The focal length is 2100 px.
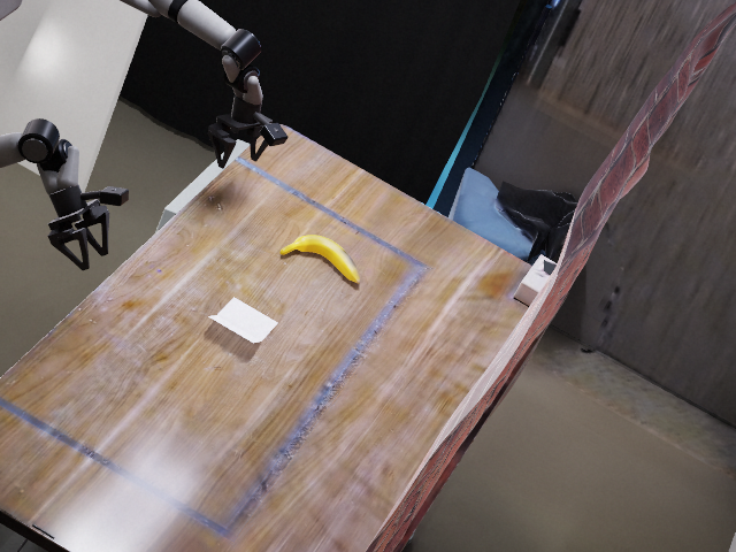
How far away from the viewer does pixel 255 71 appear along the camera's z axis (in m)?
4.202

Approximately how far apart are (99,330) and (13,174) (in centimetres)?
188.2

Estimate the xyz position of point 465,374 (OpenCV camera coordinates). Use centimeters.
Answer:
(19.4, 19.6, 419.9)

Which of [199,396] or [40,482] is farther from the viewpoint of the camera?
[199,396]

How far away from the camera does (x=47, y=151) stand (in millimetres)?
3739

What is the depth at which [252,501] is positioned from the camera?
367.7 cm

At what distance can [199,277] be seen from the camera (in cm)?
412.8

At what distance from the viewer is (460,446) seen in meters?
4.012

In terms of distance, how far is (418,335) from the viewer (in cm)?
424.5

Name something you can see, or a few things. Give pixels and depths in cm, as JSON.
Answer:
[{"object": "folded white paper", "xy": [237, 320], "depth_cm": 406.2}]

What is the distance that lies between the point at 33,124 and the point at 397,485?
0.927m

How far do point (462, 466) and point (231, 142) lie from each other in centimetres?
148.5

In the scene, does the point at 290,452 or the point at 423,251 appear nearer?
the point at 290,452

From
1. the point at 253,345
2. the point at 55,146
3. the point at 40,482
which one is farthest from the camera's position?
the point at 253,345

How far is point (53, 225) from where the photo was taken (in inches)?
148.10

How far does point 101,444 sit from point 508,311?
43.70 inches

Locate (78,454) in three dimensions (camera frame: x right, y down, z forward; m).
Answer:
(-0.496, 0.307, 3.610)

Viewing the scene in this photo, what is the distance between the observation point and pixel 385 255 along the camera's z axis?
14.517 feet
